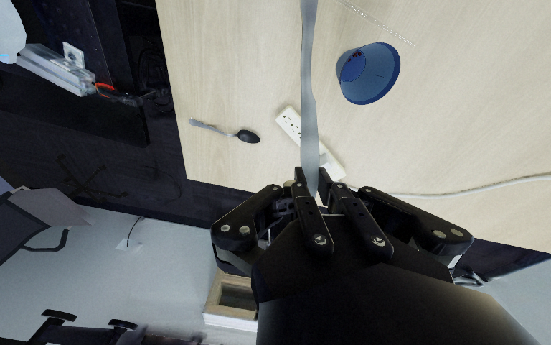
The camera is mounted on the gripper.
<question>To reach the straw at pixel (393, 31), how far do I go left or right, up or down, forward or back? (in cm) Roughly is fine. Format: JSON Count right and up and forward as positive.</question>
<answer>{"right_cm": 18, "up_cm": 18, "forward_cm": 23}</answer>
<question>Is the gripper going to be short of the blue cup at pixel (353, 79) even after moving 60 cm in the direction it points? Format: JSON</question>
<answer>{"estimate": false}</answer>
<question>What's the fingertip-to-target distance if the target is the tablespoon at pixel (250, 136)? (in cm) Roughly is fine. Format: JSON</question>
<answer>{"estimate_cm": 34}</answer>
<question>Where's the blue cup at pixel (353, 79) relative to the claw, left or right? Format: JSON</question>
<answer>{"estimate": "right"}</answer>
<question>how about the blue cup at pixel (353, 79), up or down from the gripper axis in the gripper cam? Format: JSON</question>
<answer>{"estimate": "up"}</answer>
